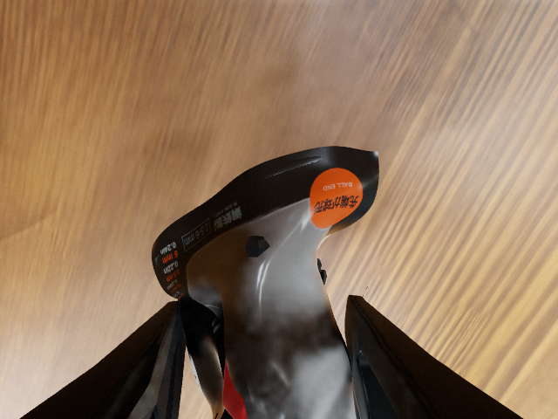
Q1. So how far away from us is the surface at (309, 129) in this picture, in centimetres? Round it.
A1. 15

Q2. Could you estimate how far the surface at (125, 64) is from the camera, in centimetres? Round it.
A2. 13

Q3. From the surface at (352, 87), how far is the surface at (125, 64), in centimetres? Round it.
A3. 10

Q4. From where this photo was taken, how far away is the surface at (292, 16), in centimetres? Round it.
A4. 13

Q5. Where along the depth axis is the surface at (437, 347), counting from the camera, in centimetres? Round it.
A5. 19

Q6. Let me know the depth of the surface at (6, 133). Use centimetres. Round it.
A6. 14

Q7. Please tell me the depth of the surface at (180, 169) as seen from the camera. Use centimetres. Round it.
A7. 15

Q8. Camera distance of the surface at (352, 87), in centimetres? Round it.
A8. 14

